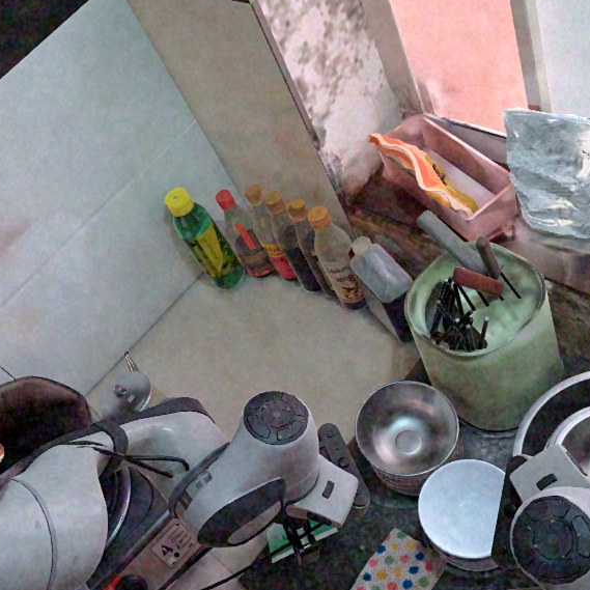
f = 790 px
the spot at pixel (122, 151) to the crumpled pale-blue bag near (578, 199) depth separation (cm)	34
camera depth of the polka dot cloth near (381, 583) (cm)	116
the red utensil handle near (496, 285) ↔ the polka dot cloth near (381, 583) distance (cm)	47
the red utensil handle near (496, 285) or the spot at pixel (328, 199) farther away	spot at pixel (328, 199)
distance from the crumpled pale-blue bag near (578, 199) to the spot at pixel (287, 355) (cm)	60
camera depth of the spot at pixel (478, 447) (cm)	124
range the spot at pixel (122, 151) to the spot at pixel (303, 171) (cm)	34
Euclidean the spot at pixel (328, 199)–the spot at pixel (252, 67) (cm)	29
